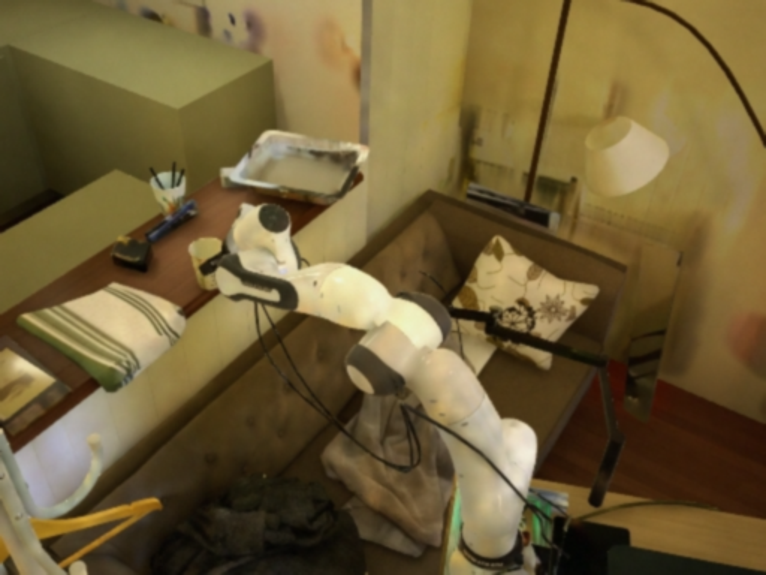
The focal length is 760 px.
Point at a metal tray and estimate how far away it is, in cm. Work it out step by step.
Pixel: (293, 165)
Endpoints: (243, 158), (355, 177)
Size in the image = sqrt((355 - 243)^2 + (177 - 158)^2) = 114 px
Actual size: about 35.1 cm
Distance = focal length * actual size / size in the image = 760 * 35.1 / 114 = 234.0 cm
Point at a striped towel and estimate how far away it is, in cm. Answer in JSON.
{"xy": [141, 325], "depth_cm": 179.7}
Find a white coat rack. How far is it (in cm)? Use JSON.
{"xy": [21, 548], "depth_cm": 100.8}
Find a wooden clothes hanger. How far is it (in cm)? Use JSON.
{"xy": [139, 509], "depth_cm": 129.1}
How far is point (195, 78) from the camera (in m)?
3.240
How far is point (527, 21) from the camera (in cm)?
266.8
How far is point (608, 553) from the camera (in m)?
1.534
